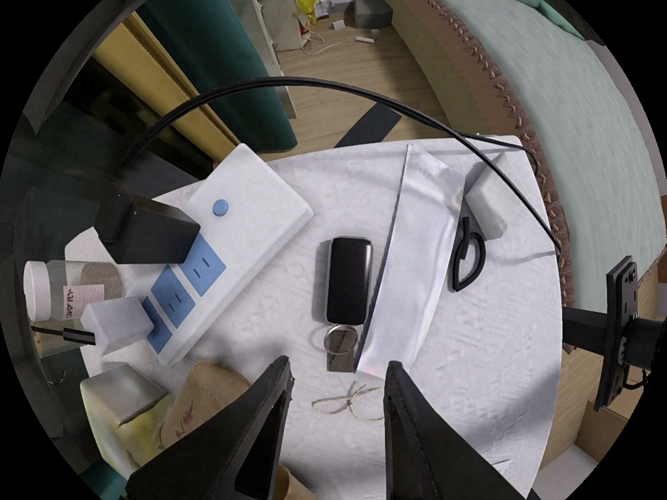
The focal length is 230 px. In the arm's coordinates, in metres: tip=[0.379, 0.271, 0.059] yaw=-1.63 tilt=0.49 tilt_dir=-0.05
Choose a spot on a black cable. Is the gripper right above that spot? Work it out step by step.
Black cable: at (386, 101)
Spot straight below the gripper: (342, 325)
Error right in the image ≈ 0.020 m
Error up in the image ≈ 0.129 m
Image right, in the arm's axes = (cos(yaw), sin(yaw)) = (cos(-1.63), sin(-1.63)) = (-0.059, -0.998)
Image up, in the arm's axes = (-sin(yaw), cos(yaw)) = (0.998, -0.059)
Move = error right × image right + error up × image up = 0.020 × (-0.059, -0.998) + 0.129 × (0.998, -0.059) = (0.128, -0.028) m
Goal = tip + move = (0.379, 0.271) + (0.128, -0.028) = (0.507, 0.243) m
Length of the move = √(0.128² + (-0.028)²) = 0.131 m
Lined up (within 0.02 m)? 0.131 ≥ 0.02, so no
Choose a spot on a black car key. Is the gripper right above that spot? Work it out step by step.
Black car key: at (348, 249)
Spot straight below the gripper: (342, 325)
Error right in the image ≈ 0.002 m
Error up in the image ≈ 0.054 m
Image right, in the arm's axes = (cos(yaw), sin(yaw)) = (cos(-1.63), sin(-1.63)) = (-0.059, -0.998)
Image up, in the arm's axes = (-sin(yaw), cos(yaw)) = (0.998, -0.059)
Move = error right × image right + error up × image up = 0.002 × (-0.059, -0.998) + 0.054 × (0.998, -0.059) = (0.054, -0.005) m
Goal = tip + move = (0.379, 0.271) + (0.054, -0.005) = (0.433, 0.266) m
Length of the move = √(0.054² + (-0.005)²) = 0.054 m
Lined up (within 0.02 m)? 0.054 ≥ 0.02, so no
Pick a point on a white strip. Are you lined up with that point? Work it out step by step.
White strip: at (408, 312)
Spot straight below the gripper: (342, 325)
Error right in the image ≈ 0.047 m
Error up in the image ≈ 0.011 m
Image right, in the arm's axes = (cos(yaw), sin(yaw)) = (cos(-1.63), sin(-1.63)) = (-0.059, -0.998)
Image up, in the arm's axes = (-sin(yaw), cos(yaw)) = (0.998, -0.059)
Move = error right × image right + error up × image up = 0.047 × (-0.059, -0.998) + 0.011 × (0.998, -0.059) = (0.008, -0.048) m
Goal = tip + move = (0.379, 0.271) + (0.008, -0.048) = (0.387, 0.223) m
Length of the move = √(0.008² + (-0.048)²) = 0.049 m
Lined up (within 0.02 m)? 0.049 ≥ 0.02, so no
